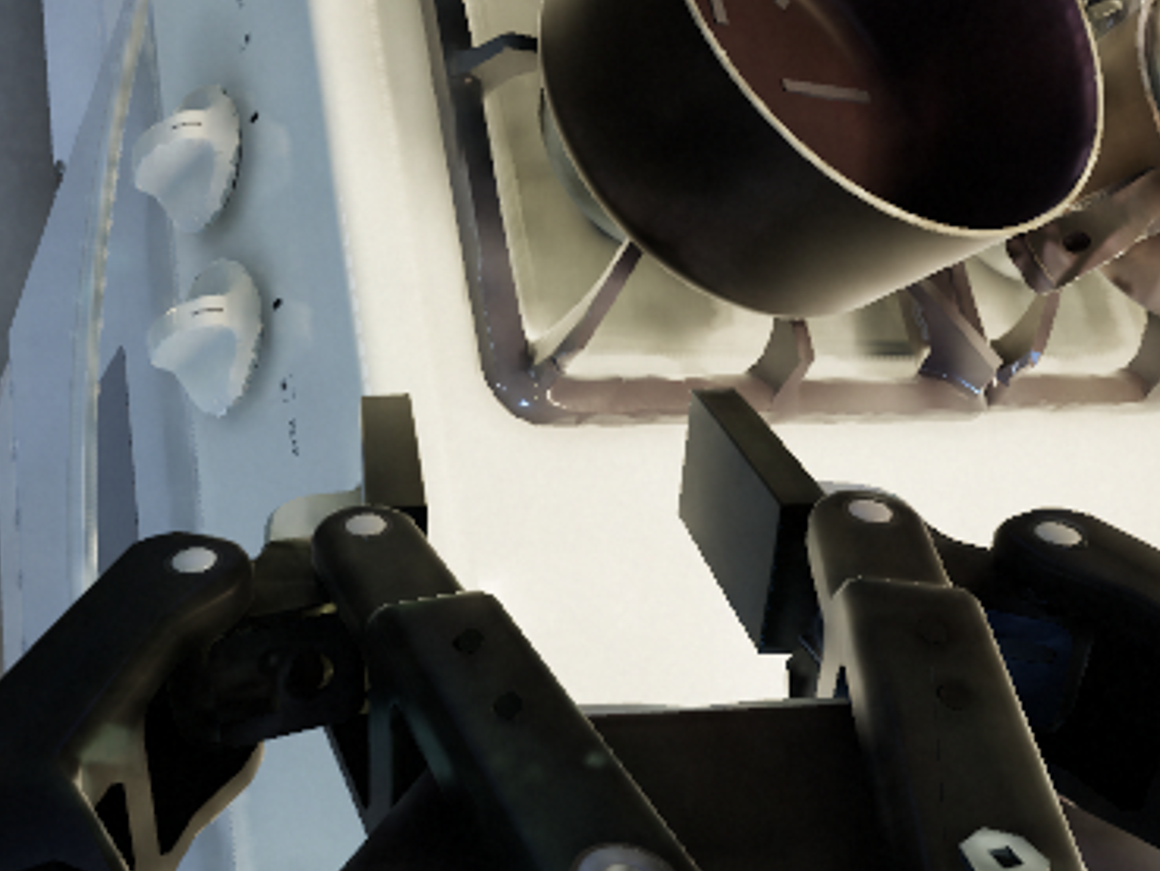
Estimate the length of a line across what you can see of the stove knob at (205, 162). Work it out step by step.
Actual size: about 3.5 cm
Endpoints: (162, 122), (232, 188)
Size in pixels = sqrt((232 - 162)^2 + (188 - 122)^2) = 96 px
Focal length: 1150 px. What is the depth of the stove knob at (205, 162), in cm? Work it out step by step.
Depth = focal length * actual size / size in pixels = 1150 * 3.5 / 96 = 41.9 cm
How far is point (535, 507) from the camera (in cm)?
37.8
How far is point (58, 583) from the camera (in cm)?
77.3
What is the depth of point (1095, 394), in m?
0.509
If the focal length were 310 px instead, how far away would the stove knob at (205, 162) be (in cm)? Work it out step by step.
Depth = focal length * actual size / size in pixels = 310 * 3.5 / 96 = 11.3 cm
